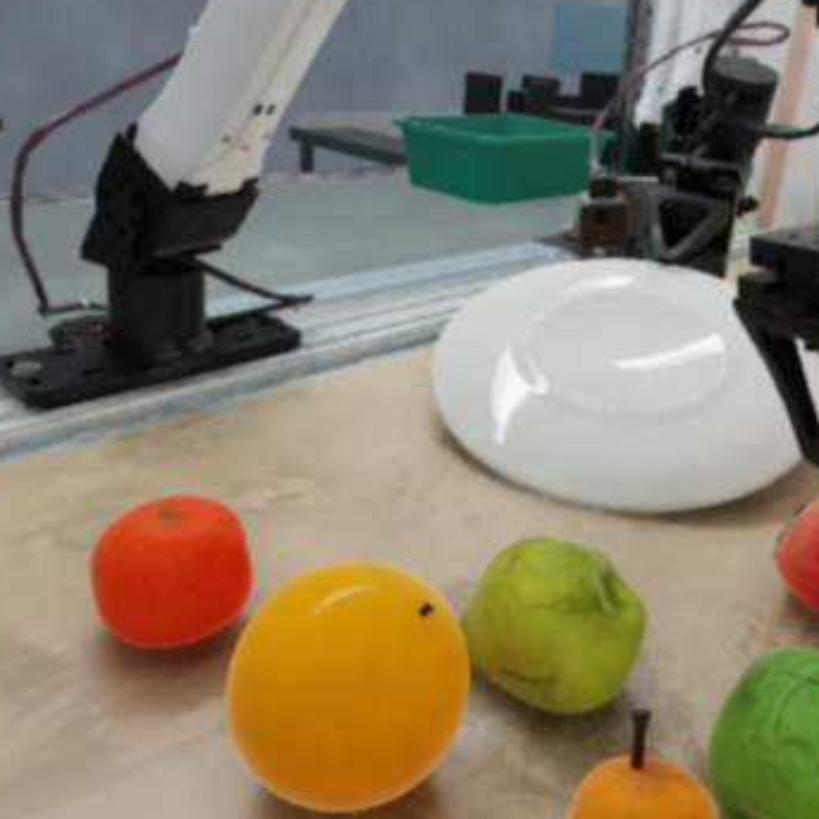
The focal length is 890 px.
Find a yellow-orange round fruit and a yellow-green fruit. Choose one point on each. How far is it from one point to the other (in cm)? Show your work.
Yellow-orange round fruit: pixel (364, 700), depth ≈ 25.5 cm
Yellow-green fruit: pixel (538, 622), depth ≈ 31.9 cm
Difference across the image ≈ 5.2 cm
Depth difference = 31.9 - 25.5 = 6.4 cm
Distance = √(difference across the image² + depth difference²) = √(5.2² + 6.4²) = 8.2 cm
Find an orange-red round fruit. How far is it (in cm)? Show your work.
Location: (161, 574)
Opposite edges: (153, 501), (188, 641)
Apparent size = √((188 - 153)² + (641 - 501)²) = 144 px
True size ≈ 5.6 cm
Distance from the camera = focal length · true size / apparent size = 890 · 5.6 / 144 = 34.6 cm
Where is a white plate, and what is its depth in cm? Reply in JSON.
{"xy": [588, 364], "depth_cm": 56.0}
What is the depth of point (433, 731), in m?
0.268
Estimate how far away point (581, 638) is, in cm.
32.0
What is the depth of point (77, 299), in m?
0.689
